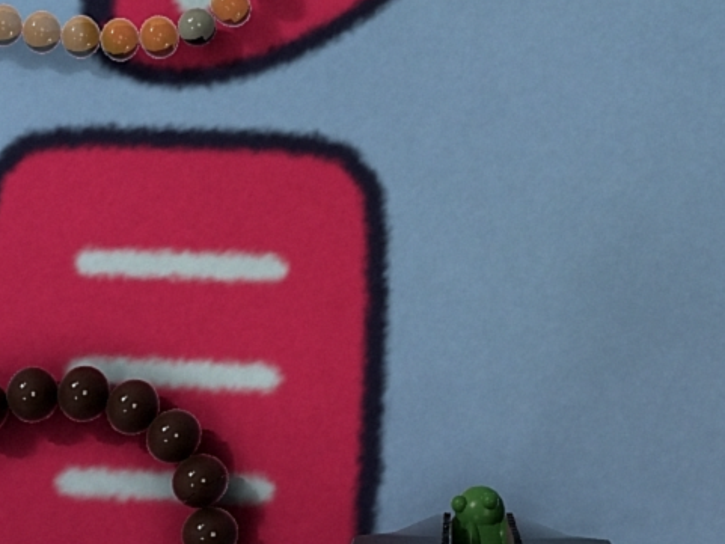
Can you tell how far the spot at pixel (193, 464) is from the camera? 26.4 cm
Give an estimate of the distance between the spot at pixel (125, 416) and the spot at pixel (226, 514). 2.5 cm
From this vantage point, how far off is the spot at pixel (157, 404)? 27.0 cm
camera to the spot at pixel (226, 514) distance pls 26.5 cm
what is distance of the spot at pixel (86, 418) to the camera 26.9 cm
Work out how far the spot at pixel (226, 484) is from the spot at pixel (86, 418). 2.8 cm
